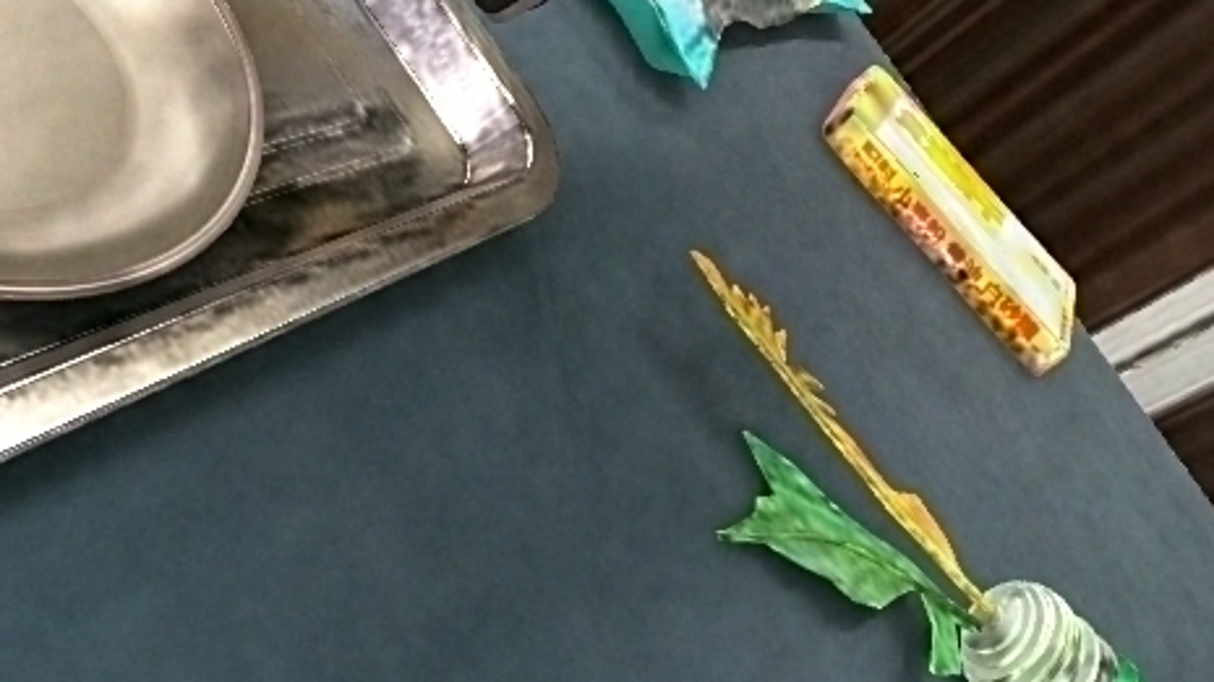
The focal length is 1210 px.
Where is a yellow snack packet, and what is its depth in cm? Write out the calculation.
Pixel: (935, 202)
Opposite edges: (843, 93), (1069, 347)
Apparent span = √((1069 − 843)² + (347 − 93)²) = 340 px
Actual span ≈ 15.2 cm
Depth = focal length × actual span ÷ apparent span = 1210 × 15.2 ÷ 340 = 54.1 cm
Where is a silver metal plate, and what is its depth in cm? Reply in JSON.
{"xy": [66, 92], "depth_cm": 28.0}
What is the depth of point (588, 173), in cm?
41.0
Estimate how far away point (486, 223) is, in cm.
32.4
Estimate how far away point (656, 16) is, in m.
0.466
